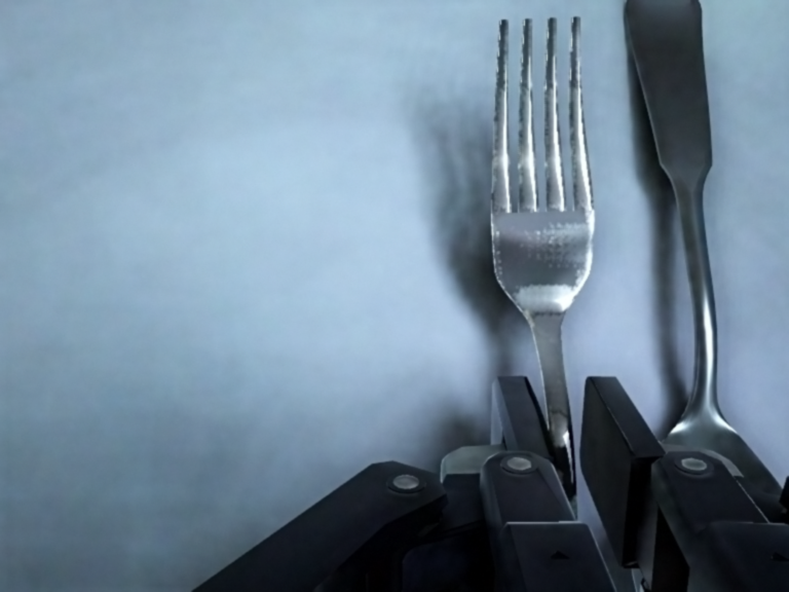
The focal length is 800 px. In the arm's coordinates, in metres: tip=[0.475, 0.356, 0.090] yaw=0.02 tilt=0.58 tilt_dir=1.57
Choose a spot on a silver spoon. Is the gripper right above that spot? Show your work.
Silver spoon: pixel (676, 84)
Where the gripper would land: (536, 428)
Offset right in the picture ≈ 0.039 m
Offset up in the picture ≈ 0.089 m
Picture right, in the arm's axes = (cos(yaw), sin(yaw)) = (cos(0.02), sin(0.02)) = (1.000, 0.020)
Picture up, in the arm's axes = (-sin(yaw), cos(yaw)) = (-0.020, 1.000)
Move = offset right × picture right + offset up × picture up = 0.039 × (1.000, 0.020) + 0.089 × (-0.020, 1.000) = (0.037, 0.090) m
Target = tip + move = (0.475, 0.356) + (0.037, 0.090) = (0.512, 0.446) m
Distance to move = √(0.037² + 0.090²) = 0.097 m
Lined up (within 0.02 m)? 0.097 ≥ 0.02, so no
